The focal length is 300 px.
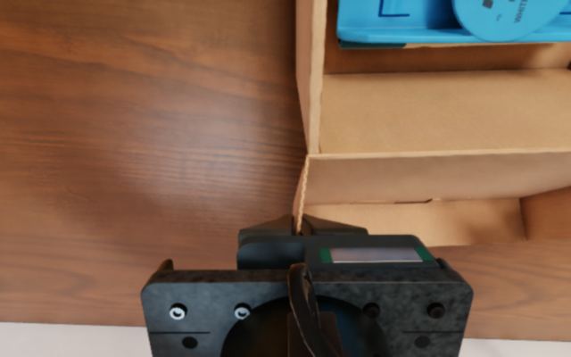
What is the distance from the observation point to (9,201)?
265 mm

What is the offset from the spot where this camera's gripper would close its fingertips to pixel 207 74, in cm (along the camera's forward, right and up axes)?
(0.9, -5.9, 9.9)

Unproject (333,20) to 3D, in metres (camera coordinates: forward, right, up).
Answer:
(0.186, 0.029, 0.097)

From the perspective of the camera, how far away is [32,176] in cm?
25.1

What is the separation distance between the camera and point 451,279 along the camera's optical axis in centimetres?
9.2

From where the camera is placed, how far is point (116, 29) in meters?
0.19

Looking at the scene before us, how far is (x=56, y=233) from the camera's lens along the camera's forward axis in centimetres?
28.9

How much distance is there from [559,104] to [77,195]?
34.8 cm

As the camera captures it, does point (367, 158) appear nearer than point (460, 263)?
Yes

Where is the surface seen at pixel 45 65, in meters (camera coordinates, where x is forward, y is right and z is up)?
(0.200, -0.159, 0.074)

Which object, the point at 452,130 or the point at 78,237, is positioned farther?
the point at 78,237

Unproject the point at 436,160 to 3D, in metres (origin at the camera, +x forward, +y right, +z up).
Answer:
(0.138, 0.069, 0.008)

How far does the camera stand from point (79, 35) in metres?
0.19

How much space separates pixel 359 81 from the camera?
0.639 feet

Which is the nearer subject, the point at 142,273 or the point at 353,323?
the point at 353,323

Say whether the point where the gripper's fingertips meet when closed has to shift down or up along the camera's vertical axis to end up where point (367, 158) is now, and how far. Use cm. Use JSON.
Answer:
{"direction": "up", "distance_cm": 3.7}

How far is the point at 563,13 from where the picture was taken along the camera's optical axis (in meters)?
0.15

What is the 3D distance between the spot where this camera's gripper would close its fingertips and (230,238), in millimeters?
123

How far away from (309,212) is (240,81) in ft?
0.39

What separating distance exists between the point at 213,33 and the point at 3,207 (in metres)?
0.25

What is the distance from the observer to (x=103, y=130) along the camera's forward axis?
228 mm

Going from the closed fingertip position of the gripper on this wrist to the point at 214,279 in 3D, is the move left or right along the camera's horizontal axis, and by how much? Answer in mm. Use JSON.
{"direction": "left", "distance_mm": 28}

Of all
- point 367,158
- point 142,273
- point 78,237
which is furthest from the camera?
point 142,273

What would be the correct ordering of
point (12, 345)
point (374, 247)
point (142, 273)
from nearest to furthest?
point (374, 247) < point (142, 273) < point (12, 345)

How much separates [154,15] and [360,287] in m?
0.19

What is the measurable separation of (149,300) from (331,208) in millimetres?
181

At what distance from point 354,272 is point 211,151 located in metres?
0.17
